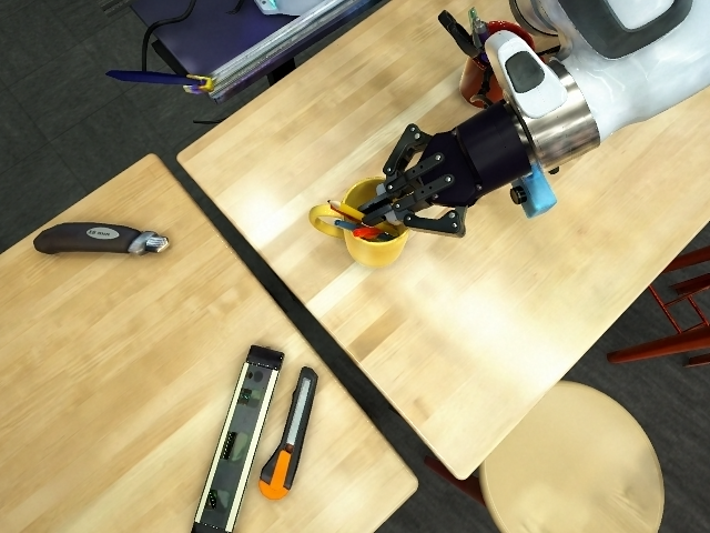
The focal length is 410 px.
<question>What's the range from the camera to the black scissors near (459, 32), in mm?</question>
<answer>480 mm</answer>
<question>camera to the long flat black bar near (240, 419) longer than camera to the spot at (671, 505)?</question>
<answer>no</answer>
<question>Which would the camera see as farther away: the spot at (423, 439) or the spot at (470, 482)?</question>
<answer>the spot at (470, 482)</answer>
<question>Judging by depth only, is the spot at (200, 265) nearer to the viewer than the spot at (174, 160)?</question>
<answer>yes</answer>
<question>Which of these is closer to the viewer: the spot at (630, 198) or the utility knife near (304, 392)?</question>
<answer>the utility knife near (304, 392)</answer>
<question>Please report the distance between the lens and the spot at (145, 524). I need it in mm.</question>
<answer>468 mm</answer>
<question>If I drew a straight line from the long flat black bar near (240, 419) to the spot at (145, 524), how long would it be, in mm?</question>
<answer>157 mm</answer>
